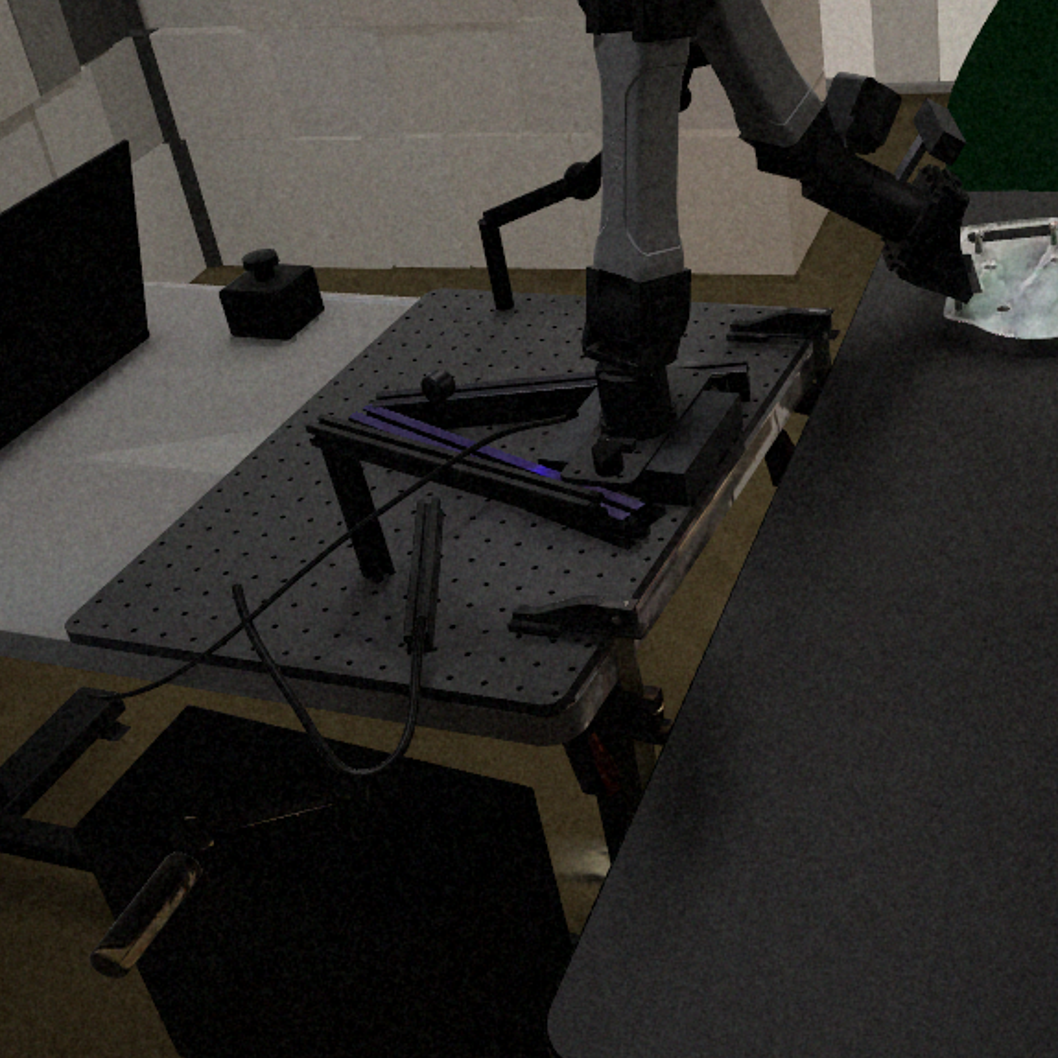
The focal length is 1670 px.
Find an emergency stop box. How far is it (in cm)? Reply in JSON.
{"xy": [258, 316], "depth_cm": 184.3}
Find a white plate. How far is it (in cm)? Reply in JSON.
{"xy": [1014, 316], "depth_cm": 165.7}
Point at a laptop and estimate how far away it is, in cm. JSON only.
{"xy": [83, 297], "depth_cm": 176.8}
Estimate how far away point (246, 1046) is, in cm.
187.8
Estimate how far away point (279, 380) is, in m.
1.77
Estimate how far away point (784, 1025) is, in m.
0.99
